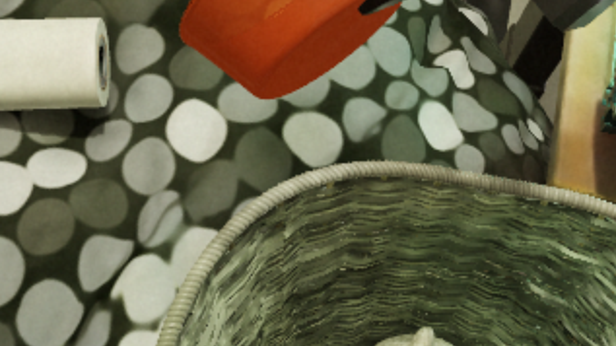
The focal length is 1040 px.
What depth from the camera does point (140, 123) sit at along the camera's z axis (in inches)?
30.24

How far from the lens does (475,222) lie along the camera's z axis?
0.547m

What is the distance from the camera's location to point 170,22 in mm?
812

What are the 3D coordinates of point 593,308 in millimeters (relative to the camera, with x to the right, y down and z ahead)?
(160, 76, 568)

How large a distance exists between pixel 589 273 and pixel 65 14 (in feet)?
1.463

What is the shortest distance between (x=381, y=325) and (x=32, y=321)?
22.7 centimetres

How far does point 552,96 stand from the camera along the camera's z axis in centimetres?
171.6

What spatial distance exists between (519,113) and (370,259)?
345mm

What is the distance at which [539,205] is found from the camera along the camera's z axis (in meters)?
0.525

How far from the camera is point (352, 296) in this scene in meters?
0.623

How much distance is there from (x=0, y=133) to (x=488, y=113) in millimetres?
375

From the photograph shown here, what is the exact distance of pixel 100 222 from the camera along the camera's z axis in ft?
2.404

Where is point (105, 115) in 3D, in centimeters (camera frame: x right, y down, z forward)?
(-14.5, -4.3, 79.6)

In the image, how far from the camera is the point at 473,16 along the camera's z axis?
988mm
